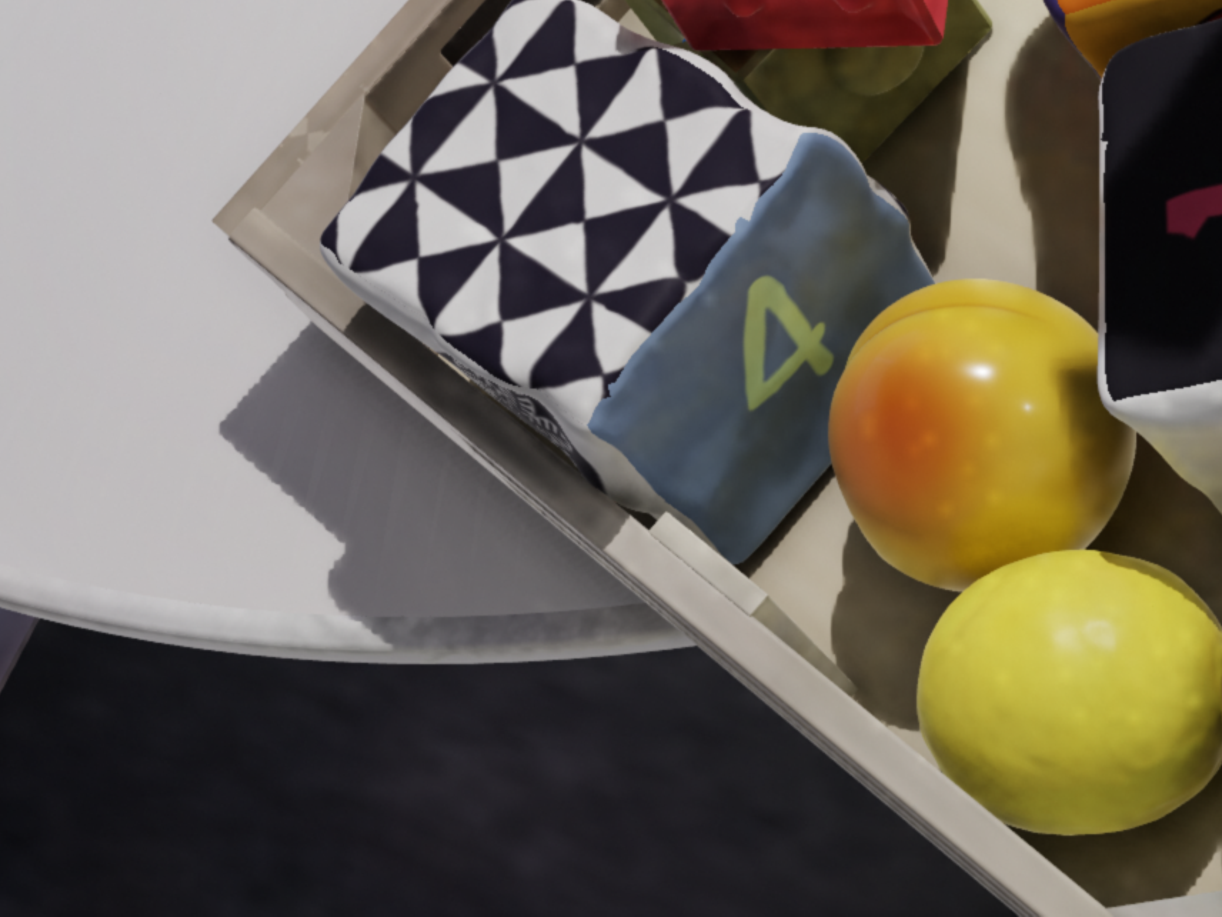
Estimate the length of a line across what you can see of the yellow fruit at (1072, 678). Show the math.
Actual size ≈ 5.4 cm
Edge pixels: (1072, 550), (1072, 835)
Size in pixels = 835 - 550 = 285 px
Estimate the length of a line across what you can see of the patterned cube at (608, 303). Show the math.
Actual size ≈ 7.8 cm
Edge pixels: (517, 417), (765, 111)
Size in pixels = √((765 - 517)² + (417 - 111)²) = 394 px
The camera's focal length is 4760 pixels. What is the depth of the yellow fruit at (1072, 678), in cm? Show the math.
Depth = focal length × actual size / size in pixels = 4760 × 5.4 / 285 = 90.2 cm
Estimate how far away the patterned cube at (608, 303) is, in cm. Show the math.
Depth = focal length × actual size / size in pixels = 4760 × 7.8 / 394 = 94.2 cm
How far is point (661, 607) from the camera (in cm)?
94.7
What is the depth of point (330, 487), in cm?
103.1
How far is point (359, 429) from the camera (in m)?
1.035
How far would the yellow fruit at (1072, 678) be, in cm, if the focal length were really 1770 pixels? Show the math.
Depth = focal length × actual size / size in pixels = 1770 × 5.4 / 285 = 33.5 cm
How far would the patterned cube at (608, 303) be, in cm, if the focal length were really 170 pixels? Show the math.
Depth = focal length × actual size / size in pixels = 170 × 7.8 / 394 = 3.4 cm
